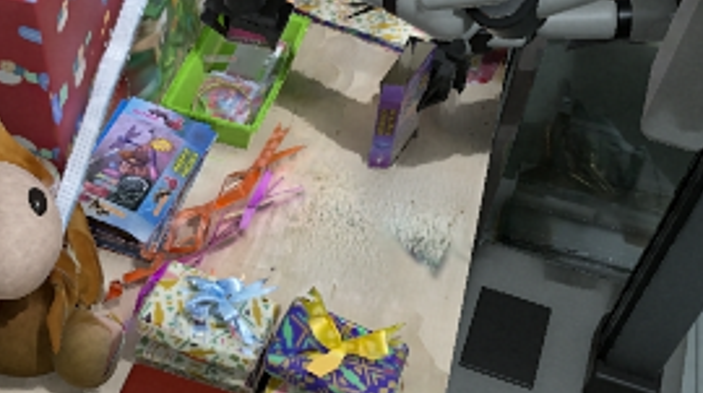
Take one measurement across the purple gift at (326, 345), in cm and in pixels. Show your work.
Actual size ≈ 15.2 cm
Edge pixels: (278, 326), (400, 375)
Size in the image = sqrt((400 - 278)^2 + (375 - 326)^2) = 131 px
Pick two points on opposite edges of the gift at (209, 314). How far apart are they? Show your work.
Actual size ≈ 9.6 cm
Edge pixels: (197, 357), (220, 278)
Size in the image = sqrt((220 - 197)^2 + (357 - 278)^2) = 82 px
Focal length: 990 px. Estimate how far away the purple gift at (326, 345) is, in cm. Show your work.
Depth = focal length * actual size / size in the image = 990 * 15.2 / 131 = 114.9 cm
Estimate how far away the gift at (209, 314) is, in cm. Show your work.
Depth = focal length * actual size / size in the image = 990 * 9.6 / 82 = 115.9 cm
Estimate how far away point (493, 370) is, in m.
1.946
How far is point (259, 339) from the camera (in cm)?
116.2
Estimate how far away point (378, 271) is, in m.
1.338
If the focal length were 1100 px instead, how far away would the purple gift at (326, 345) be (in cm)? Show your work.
Depth = focal length * actual size / size in the image = 1100 * 15.2 / 131 = 127.6 cm
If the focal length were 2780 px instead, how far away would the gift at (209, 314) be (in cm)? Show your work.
Depth = focal length * actual size / size in the image = 2780 * 9.6 / 82 = 325.5 cm
